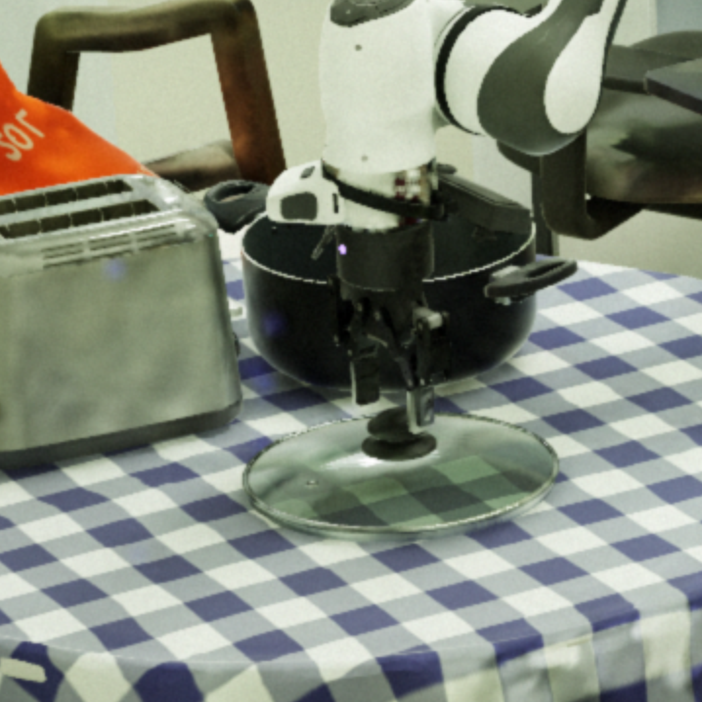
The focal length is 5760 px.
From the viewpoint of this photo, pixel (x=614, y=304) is 4.86 m away.
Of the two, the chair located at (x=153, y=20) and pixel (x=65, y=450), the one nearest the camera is pixel (x=65, y=450).
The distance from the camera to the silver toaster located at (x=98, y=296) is 4.55 m.
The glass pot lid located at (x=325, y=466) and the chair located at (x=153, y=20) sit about 1.23 m from each other.
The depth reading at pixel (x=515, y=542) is 4.38 m.
